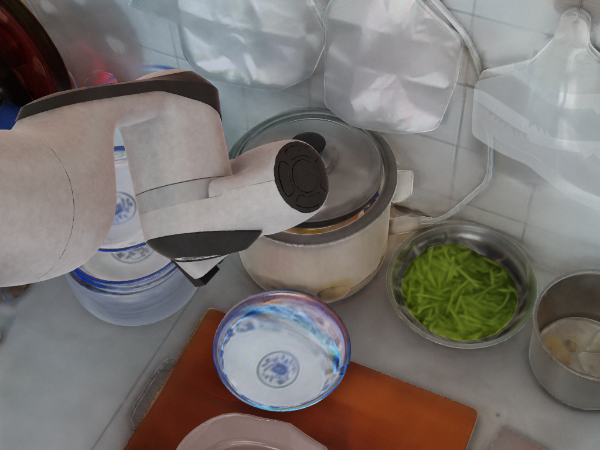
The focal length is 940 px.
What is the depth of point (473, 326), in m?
1.27
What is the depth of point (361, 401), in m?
1.21
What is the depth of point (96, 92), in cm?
74.9
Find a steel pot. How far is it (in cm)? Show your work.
Pixel: (566, 302)
Opposite edges: (564, 273), (564, 402)
Span in pixels = 402 - 273 = 129 px
Physical span ~ 16.5 cm
Depth = focal length * physical span / span in pixels = 940 * 16.5 / 129 = 120.2 cm
